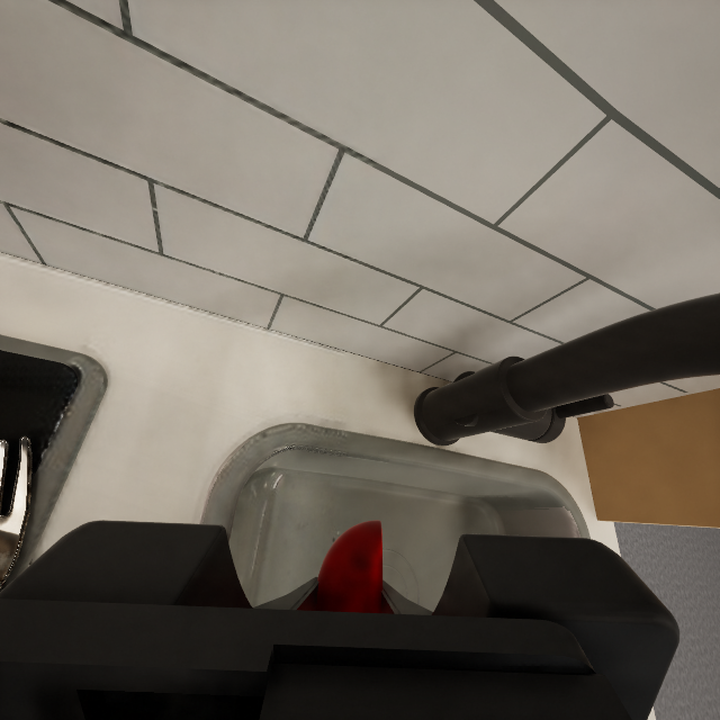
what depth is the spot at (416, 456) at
0.184 m
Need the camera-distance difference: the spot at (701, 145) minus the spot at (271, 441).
-0.076 m
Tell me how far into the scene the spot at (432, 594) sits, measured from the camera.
0.230 m
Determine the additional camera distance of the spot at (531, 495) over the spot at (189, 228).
0.114 m
